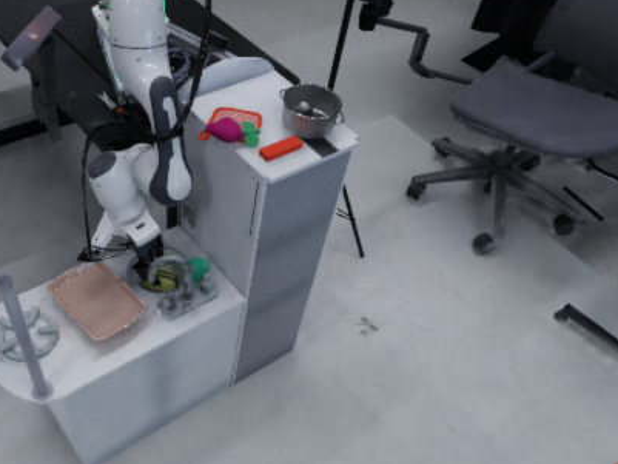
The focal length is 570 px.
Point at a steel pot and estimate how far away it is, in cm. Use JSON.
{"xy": [301, 124], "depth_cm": 116.4}
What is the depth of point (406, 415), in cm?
175.3
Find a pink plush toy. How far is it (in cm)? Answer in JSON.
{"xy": [224, 131], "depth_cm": 112.0}
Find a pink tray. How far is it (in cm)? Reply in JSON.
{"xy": [100, 301], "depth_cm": 133.4}
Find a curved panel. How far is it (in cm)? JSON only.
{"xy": [248, 68], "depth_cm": 129.6}
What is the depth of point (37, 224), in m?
2.109
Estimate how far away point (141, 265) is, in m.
1.341
